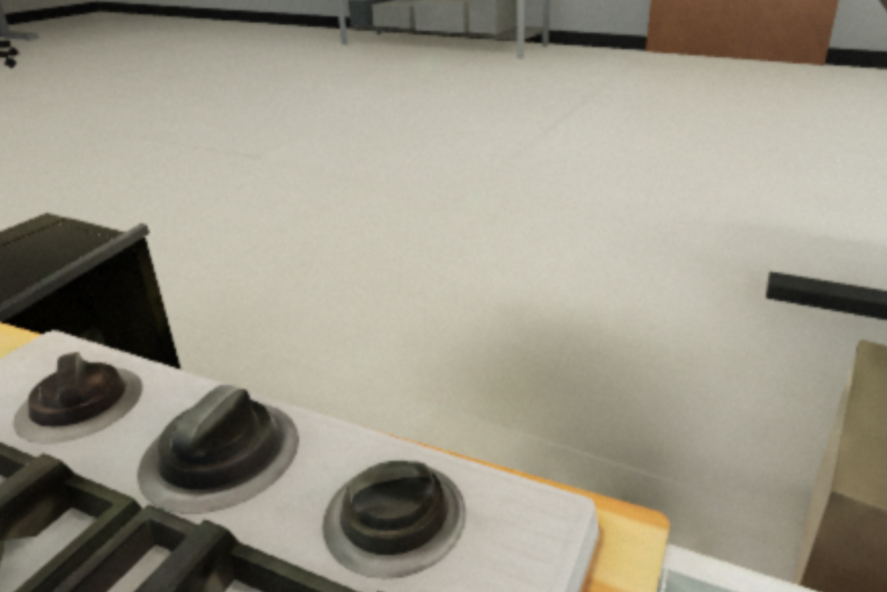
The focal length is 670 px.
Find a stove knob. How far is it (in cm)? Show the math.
Location: (386, 506)
Edge pixels: (340, 508), (448, 508)
Span in the image = 448 - 340 = 108 px
True span ≈ 3.7 cm
Distance = focal length × true span / span in the image = 670 × 3.7 / 108 = 23.0 cm
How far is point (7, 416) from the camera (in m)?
0.290
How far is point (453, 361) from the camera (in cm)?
128.4
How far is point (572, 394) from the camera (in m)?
1.195
